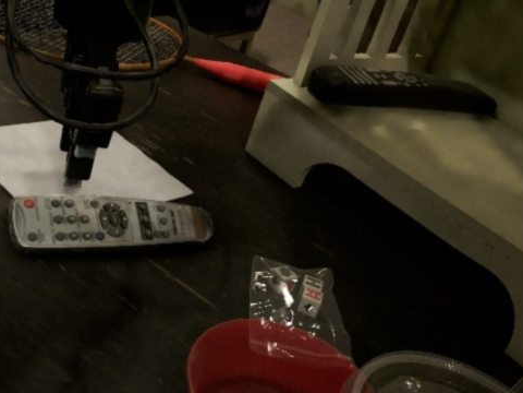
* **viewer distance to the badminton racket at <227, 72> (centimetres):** 95.6
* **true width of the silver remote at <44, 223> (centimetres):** 4.7
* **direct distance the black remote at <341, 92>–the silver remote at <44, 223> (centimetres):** 34.0
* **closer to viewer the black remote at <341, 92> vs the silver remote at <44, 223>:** silver remote
